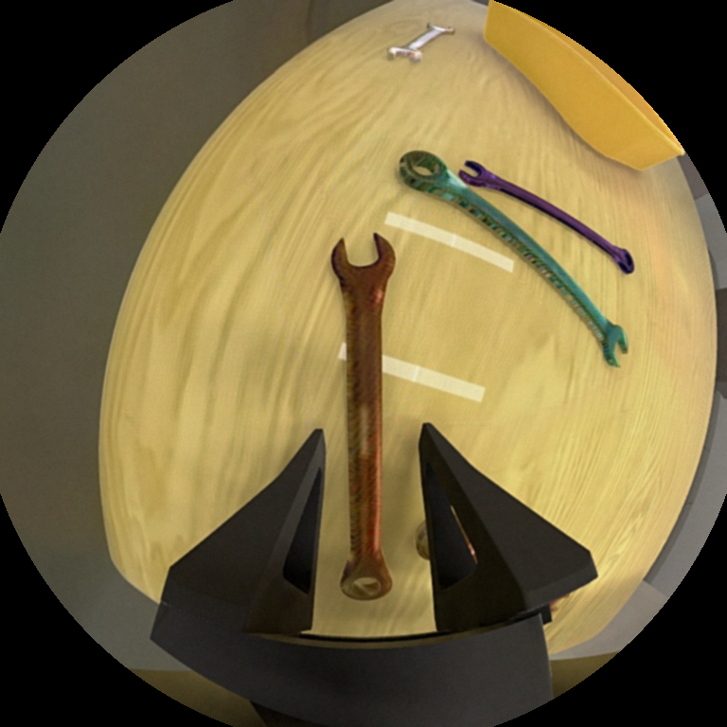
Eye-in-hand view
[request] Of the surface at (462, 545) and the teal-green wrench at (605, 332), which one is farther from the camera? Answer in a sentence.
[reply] The farther one is the teal-green wrench at (605, 332).
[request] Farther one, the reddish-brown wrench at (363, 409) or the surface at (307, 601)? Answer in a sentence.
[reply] That would be the reddish-brown wrench at (363, 409).
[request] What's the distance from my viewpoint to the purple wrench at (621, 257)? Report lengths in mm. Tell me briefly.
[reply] Roughly 108 mm from the viewpoint.
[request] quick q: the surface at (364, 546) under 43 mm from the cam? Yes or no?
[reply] No.
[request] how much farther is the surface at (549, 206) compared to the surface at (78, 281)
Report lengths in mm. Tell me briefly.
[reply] Estimated 31 mm.
